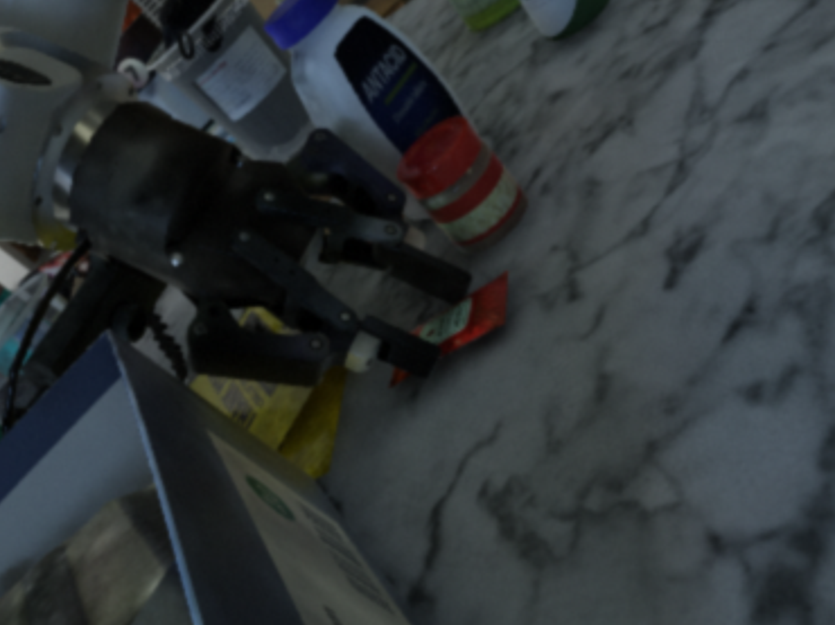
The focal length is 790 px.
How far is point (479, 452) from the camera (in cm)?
30.9
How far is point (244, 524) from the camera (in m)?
0.212
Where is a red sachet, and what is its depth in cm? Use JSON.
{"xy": [484, 310], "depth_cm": 35.5}
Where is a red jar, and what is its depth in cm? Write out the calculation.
Pixel: (488, 183)
Edge pixels: (444, 232), (509, 174)
Apparent size = √((509 - 444)² + (232 - 174)²) = 87 px
Real size ≈ 4.3 cm
Depth = focal length · real size / apparent size = 790 · 4.3 / 87 = 39.0 cm
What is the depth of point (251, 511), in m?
0.228
